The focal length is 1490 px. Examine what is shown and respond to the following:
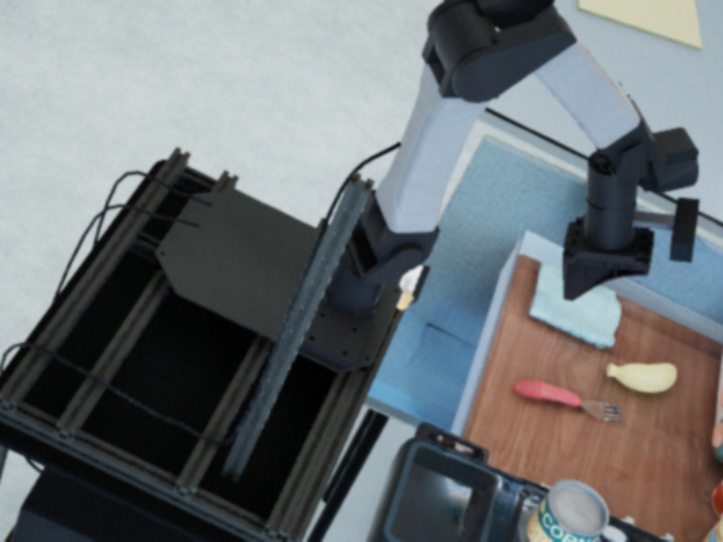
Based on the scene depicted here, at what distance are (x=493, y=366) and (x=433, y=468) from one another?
206mm

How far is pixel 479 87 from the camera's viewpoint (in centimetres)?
144.4

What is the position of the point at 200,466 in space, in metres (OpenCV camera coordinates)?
(-0.164, 0.200, 1.514)

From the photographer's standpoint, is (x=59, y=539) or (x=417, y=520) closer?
(x=417, y=520)

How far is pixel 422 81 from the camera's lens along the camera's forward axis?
1.504 metres

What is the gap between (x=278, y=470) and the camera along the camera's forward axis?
159.4 centimetres

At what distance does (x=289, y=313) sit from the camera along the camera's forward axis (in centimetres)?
138.3

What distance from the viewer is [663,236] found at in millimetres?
1849

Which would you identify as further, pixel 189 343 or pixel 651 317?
pixel 651 317

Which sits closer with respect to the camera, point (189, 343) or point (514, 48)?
point (514, 48)

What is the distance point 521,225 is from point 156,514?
2.135ft

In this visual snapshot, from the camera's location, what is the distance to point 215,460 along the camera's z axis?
62.08 inches

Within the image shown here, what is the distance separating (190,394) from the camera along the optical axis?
162.7cm

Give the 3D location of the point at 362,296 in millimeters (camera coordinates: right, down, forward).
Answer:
(2, 28, 1668)

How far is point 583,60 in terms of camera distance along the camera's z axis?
1.489m

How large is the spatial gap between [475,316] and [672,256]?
40.5 cm

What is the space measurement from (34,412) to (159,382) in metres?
0.157
